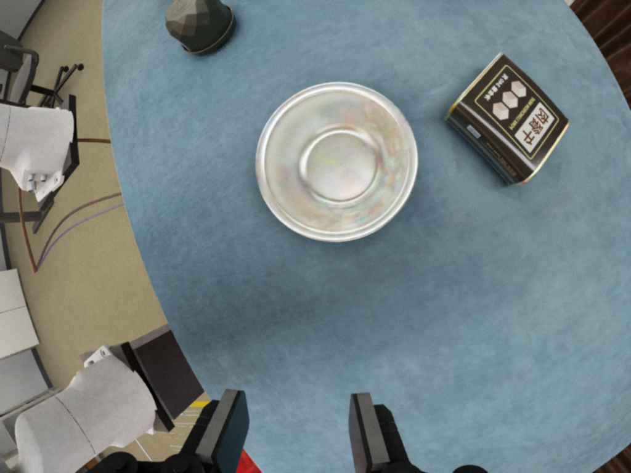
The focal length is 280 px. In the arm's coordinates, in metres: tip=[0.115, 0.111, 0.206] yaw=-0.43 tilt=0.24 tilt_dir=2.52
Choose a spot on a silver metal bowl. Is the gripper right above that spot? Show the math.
Silver metal bowl: at (328, 170)
Going straight down, the gripper lands at: (350, 292)
Gap right in the image ~ -0.023 m
Gap up in the image ~ 0.119 m
Image right, in the arm's axes = (cos(yaw), sin(yaw)) = (cos(-0.43), sin(-0.43)) = (0.909, -0.417)
Image up, in the arm's axes = (-sin(yaw), cos(yaw)) = (0.417, 0.909)
Move = gap right * image right + gap up * image up = -0.023 * (0.909, -0.417) + 0.119 * (0.417, 0.909) = (0.029, 0.118) m
New position = tip + move = (0.115, 0.111) + (0.029, 0.118) = (0.144, 0.229) m
Length of the move = sqrt(0.029**2 + 0.118**2) = 0.122 m
Lined up (within 0.02 m)? 0.122 >= 0.02, so no
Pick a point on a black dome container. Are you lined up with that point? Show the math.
Black dome container: at (190, 29)
Going straight down, the gripper lands at: (350, 292)
Gap right in the image ~ -0.166 m
Gap up in the image ~ 0.292 m
Image right, in the arm's axes = (cos(yaw), sin(yaw)) = (cos(-0.43), sin(-0.43)) = (0.909, -0.417)
Image up, in the arm's axes = (-sin(yaw), cos(yaw)) = (0.417, 0.909)
Move = gap right * image right + gap up * image up = -0.166 * (0.909, -0.417) + 0.292 * (0.417, 0.909) = (-0.029, 0.335) m
New position = tip + move = (0.115, 0.111) + (-0.029, 0.335) = (0.086, 0.446) m
Length of the move = sqrt((-0.029)**2 + 0.335**2) = 0.336 m
Lined up (within 0.02 m)? 0.336 >= 0.02, so no
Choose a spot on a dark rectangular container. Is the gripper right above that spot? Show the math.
Dark rectangular container: at (500, 116)
Going straight down, the gripper lands at: (350, 292)
Gap right in the image ~ 0.133 m
Gap up in the image ~ 0.161 m
Image right, in the arm's axes = (cos(yaw), sin(yaw)) = (cos(-0.43), sin(-0.43)) = (0.909, -0.417)
Image up, in the arm's axes = (-sin(yaw), cos(yaw)) = (0.417, 0.909)
Move = gap right * image right + gap up * image up = 0.133 * (0.909, -0.417) + 0.161 * (0.417, 0.909) = (0.188, 0.091) m
New position = tip + move = (0.115, 0.111) + (0.188, 0.091) = (0.303, 0.202) m
Length of the move = sqrt(0.188**2 + 0.091**2) = 0.209 m
Lined up (within 0.02 m)? 0.209 >= 0.02, so no
